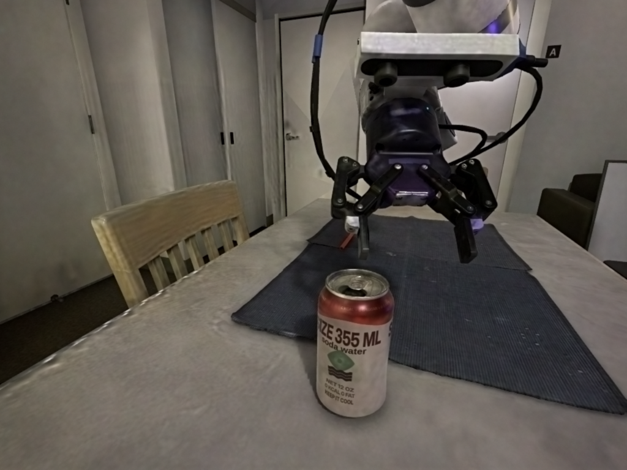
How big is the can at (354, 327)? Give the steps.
Actual size ~ 12.8 cm
Opposite edges: (353, 417), (356, 268)
Size in the image = sqrt((356 - 353)**2 + (417 - 268)**2) = 149 px
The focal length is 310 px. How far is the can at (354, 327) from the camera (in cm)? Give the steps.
Distance from the camera = focal length * actual size / size in the image = 310 * 12.8 / 149 = 26.6 cm
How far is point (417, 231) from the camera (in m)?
0.813
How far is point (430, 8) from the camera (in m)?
0.299
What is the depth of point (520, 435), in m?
0.263
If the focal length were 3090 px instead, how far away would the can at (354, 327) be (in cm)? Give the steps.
Distance from the camera = focal length * actual size / size in the image = 3090 * 12.8 / 149 = 265.4 cm
